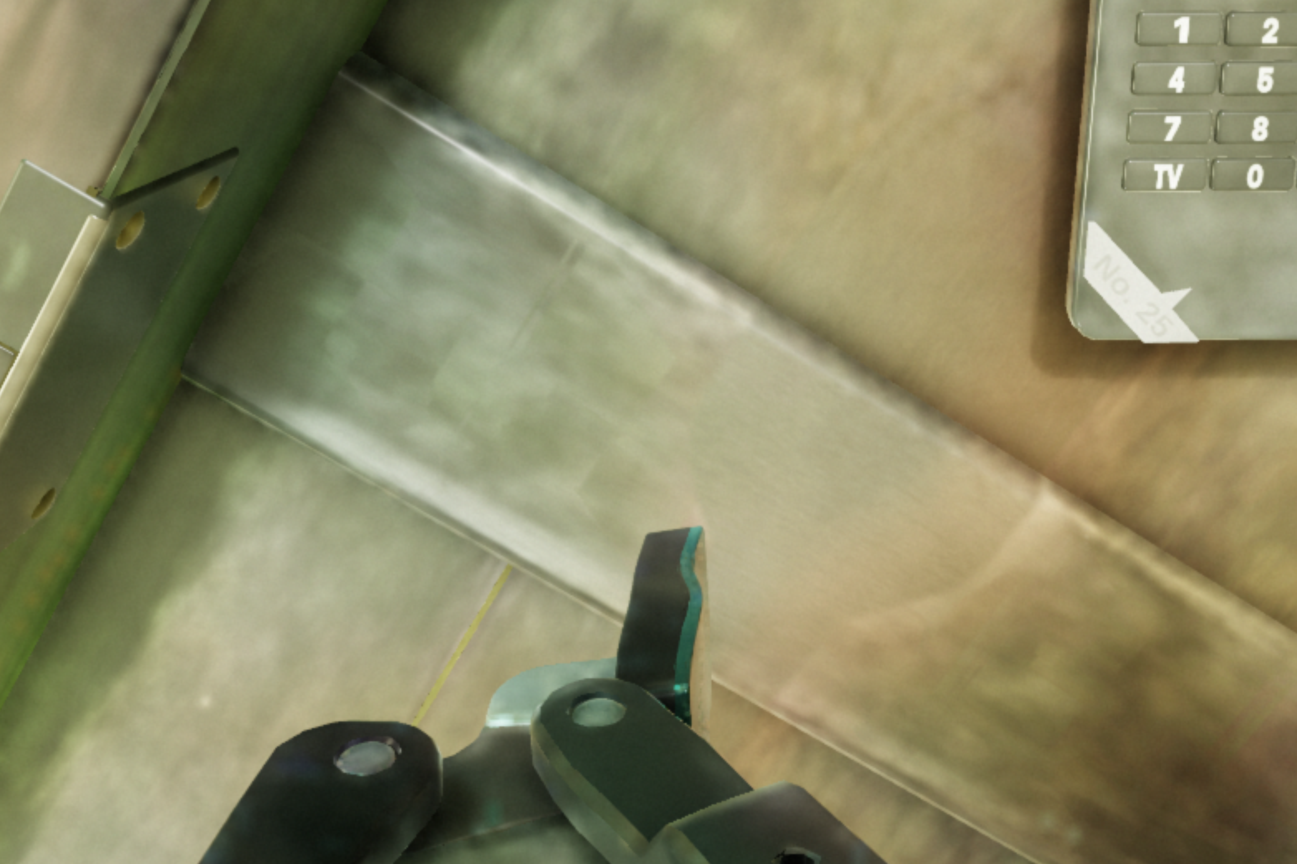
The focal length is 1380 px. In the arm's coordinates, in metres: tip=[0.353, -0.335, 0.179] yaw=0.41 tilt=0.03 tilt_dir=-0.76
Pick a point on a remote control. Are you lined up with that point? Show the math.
Remote control: at (1269, 78)
Going straight down, the gripper lands at: (916, 349)
Error right in the image: about 0.051 m
Error up in the image: about 0.052 m
Image right, in the arm's axes = (cos(yaw), sin(yaw)) = (cos(0.41), sin(0.41)) = (0.917, 0.399)
Image up, in the arm's axes = (-sin(yaw), cos(yaw)) = (-0.399, 0.917)
Move = error right * image right + error up * image up = 0.051 * (0.917, 0.399) + 0.052 * (-0.399, 0.917) = (0.026, 0.068) m
New position = tip + move = (0.353, -0.335) + (0.026, 0.068) = (0.379, -0.267) m
Length of the move = sqrt(0.026^2 + 0.068^2) = 0.073 m
Lined up (within 0.02 m)? 0.073 >= 0.02, so no
